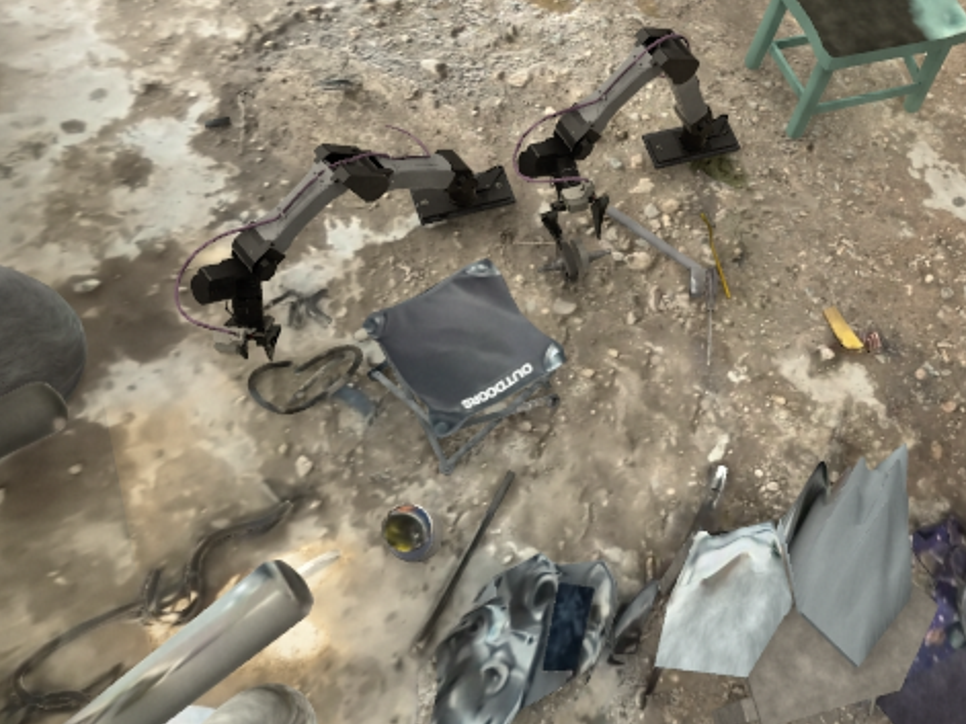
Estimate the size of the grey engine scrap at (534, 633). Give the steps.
Physical span ≈ 40.7 cm
Endpoints: (435, 699), (615, 580)
Apparent span = √((615 - 435)² + (699 - 580)²) = 216 px
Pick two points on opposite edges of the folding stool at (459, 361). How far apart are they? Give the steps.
Physical span ≈ 30.8 cm
Endpoints: (401, 399), (528, 319)
Apparent span = √((528 - 401)² + (399 - 319)²) = 150 px
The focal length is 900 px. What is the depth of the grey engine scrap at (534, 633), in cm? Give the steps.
Distance from the camera = focal length · physical span / apparent span = 900 · 40.7 / 216 = 169.6 cm
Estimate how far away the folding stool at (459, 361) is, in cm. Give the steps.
Distance from the camera = focal length · physical span / apparent span = 900 · 30.8 / 150 = 184.8 cm
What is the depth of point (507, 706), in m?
1.679
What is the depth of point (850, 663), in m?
1.578
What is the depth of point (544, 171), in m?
1.862
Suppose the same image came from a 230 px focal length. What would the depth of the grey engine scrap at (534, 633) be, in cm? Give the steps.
Distance from the camera = focal length · physical span / apparent span = 230 · 40.7 / 216 = 43.3 cm
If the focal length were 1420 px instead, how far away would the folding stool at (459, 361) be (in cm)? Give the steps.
Distance from the camera = focal length · physical span / apparent span = 1420 · 30.8 / 150 = 291.6 cm
